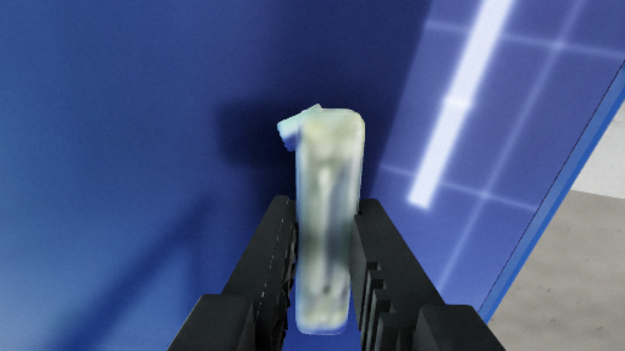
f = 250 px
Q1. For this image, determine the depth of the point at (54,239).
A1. 0.099 m

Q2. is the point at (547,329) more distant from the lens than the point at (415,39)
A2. Yes

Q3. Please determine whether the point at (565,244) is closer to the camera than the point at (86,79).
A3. No

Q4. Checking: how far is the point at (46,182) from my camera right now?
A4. 0.090 m

